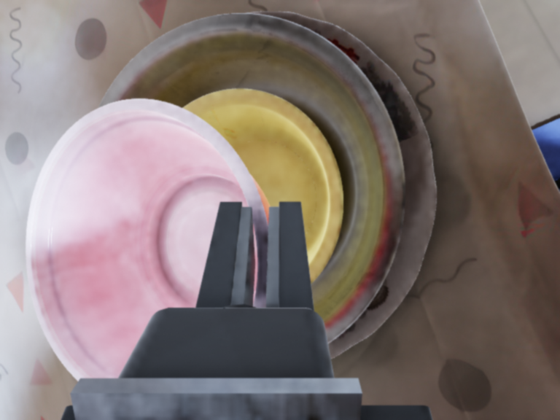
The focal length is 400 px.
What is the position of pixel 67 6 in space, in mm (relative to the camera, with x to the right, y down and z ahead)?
(-170, -163, 321)

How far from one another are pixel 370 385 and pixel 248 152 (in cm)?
16.4

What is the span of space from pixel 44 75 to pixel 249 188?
0.966ft

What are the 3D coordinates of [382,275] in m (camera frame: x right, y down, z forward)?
(0.045, 0.029, 0.178)

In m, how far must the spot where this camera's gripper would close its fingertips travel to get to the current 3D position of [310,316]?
0.08

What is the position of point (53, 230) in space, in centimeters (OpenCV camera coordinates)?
(-10.1, 0.9, 18.0)

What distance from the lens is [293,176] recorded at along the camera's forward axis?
24.0 centimetres

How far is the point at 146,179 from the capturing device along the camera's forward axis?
0.654 feet

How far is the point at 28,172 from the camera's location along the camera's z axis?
34.6cm

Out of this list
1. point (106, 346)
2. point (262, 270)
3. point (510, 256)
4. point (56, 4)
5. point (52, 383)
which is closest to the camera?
point (262, 270)

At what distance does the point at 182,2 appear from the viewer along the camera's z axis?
0.930 ft

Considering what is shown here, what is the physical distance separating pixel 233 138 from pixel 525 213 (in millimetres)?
176

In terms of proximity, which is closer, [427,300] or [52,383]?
[427,300]

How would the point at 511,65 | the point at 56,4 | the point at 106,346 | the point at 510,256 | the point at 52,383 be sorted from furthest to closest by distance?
the point at 511,65 → the point at 52,383 → the point at 56,4 → the point at 510,256 → the point at 106,346

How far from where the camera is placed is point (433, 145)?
0.756 ft

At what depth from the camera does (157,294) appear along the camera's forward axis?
8.07 inches

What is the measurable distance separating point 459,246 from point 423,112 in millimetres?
79

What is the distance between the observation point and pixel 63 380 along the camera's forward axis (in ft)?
1.13

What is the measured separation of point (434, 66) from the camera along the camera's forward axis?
228 millimetres

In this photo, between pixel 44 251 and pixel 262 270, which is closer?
pixel 262 270

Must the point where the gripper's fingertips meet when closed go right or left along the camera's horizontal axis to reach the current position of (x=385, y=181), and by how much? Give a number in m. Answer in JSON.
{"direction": "right", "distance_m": 0.052}

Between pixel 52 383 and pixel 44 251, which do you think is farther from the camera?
pixel 52 383

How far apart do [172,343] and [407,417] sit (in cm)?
4.7

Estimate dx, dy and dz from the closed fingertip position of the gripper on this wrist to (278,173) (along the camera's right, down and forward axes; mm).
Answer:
(5, -30, 114)

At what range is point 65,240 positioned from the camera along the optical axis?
185 mm

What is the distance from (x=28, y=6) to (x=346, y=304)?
35.5 cm

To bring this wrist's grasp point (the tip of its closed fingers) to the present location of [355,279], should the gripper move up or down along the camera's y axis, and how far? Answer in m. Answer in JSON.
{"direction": "down", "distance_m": 0.024}
